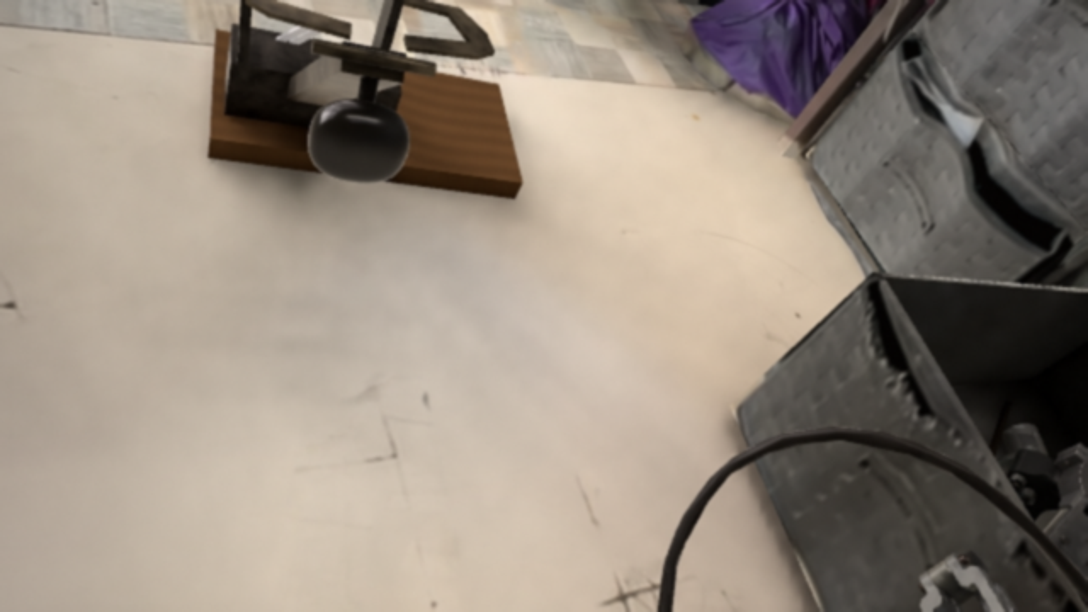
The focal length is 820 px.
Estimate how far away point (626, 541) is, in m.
0.600
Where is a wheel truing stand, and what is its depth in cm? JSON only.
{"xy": [301, 79], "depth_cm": 58.8}
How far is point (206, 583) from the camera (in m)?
0.477
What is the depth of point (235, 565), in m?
0.489
